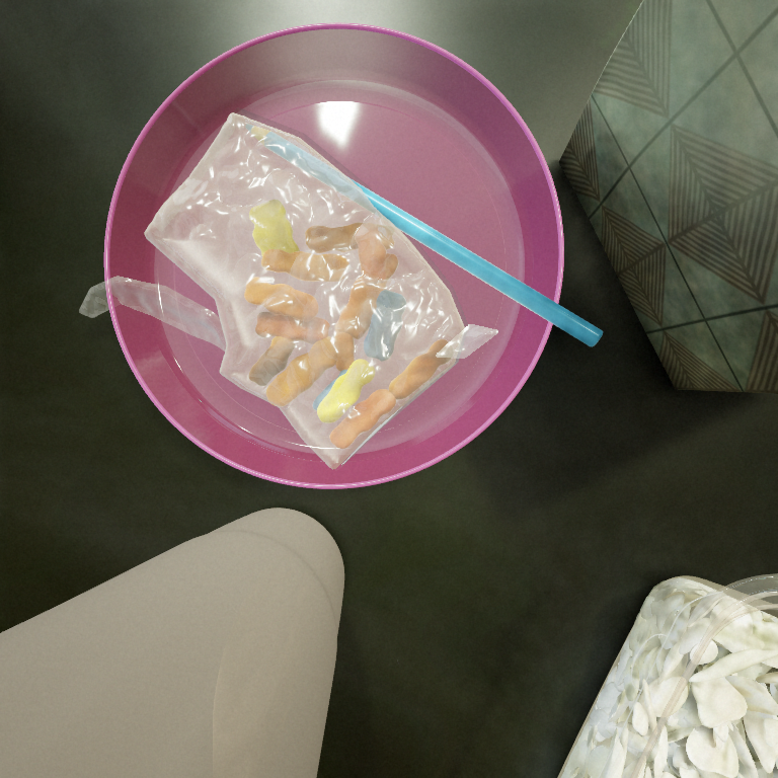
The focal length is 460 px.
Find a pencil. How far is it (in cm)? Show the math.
Position in the image: (569, 325)
Opposite edges: (368, 199), (598, 340)
Size in the image = √((598 − 368)² + (340 − 199)²) = 270 px
Physical size ≈ 10.6 cm
Distance from the camera = focal length × physical size ÷ size in the image = 460 × 10.6 ÷ 270 = 18.1 cm
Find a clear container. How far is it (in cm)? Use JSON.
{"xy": [625, 733], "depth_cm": 14.3}
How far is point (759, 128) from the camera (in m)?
0.103
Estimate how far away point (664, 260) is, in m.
0.163
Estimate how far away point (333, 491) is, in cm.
21.0
